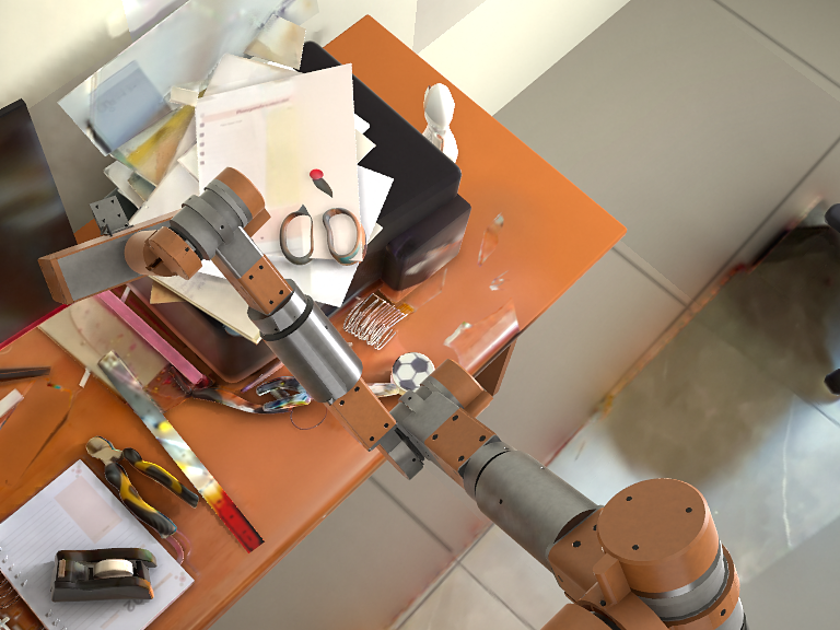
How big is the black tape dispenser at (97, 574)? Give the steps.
Actual size ≈ 11.0 cm
Edges: (51, 576), (148, 572)
Size in pixels = sqrt((148 - 51)^2 + (576 - 572)^2) = 97 px
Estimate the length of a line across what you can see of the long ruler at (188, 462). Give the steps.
Actual size ≈ 32.3 cm
Edges: (104, 357), (256, 547)
Size in pixels = sqrt((256 - 104)^2 + (547 - 357)^2) = 243 px
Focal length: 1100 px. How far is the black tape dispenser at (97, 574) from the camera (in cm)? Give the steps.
Distance from the camera = focal length * actual size / size in pixels = 1100 * 11.0 / 97 = 124.7 cm
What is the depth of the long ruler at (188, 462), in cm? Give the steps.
Distance from the camera = focal length * actual size / size in pixels = 1100 * 32.3 / 243 = 146.2 cm
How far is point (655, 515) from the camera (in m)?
0.713
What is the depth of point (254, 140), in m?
1.316
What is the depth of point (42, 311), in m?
1.351
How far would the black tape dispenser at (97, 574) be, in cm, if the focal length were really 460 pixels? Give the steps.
Distance from the camera = focal length * actual size / size in pixels = 460 * 11.0 / 97 = 52.2 cm
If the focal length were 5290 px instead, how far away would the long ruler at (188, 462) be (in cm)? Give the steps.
Distance from the camera = focal length * actual size / size in pixels = 5290 * 32.3 / 243 = 703.2 cm
